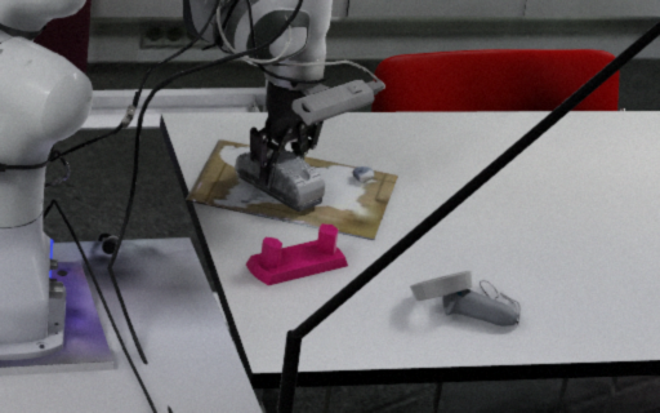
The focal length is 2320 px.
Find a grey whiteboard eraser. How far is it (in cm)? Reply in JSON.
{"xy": [297, 195], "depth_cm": 346.7}
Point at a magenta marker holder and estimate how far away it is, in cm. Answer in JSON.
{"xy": [321, 249], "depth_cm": 337.3}
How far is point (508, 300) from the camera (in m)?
3.342
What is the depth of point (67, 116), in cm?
290.6
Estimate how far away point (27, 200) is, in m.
3.027
